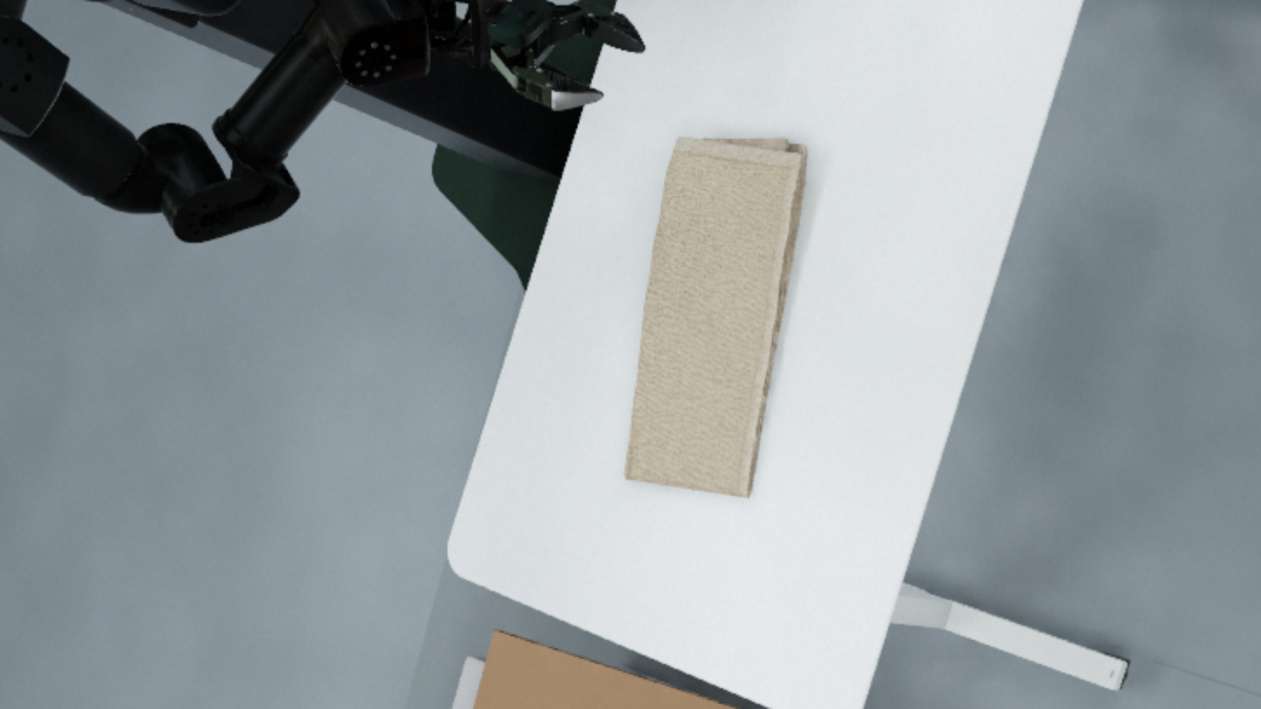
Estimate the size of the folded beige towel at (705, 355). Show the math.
Real size ≈ 39.3 cm
Opposite edges: (683, 488), (742, 139)
Apparent size = √((742 - 683)² + (488 - 139)²) = 354 px
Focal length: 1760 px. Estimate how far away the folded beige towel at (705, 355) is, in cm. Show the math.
Distance = focal length · real size / apparent size = 1760 · 39.3 / 354 = 195.4 cm
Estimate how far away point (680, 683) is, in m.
2.853
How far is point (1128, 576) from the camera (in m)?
2.521
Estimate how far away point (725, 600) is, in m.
1.910
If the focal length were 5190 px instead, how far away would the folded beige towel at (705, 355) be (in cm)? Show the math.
Distance = focal length · real size / apparent size = 5190 · 39.3 / 354 = 576.2 cm
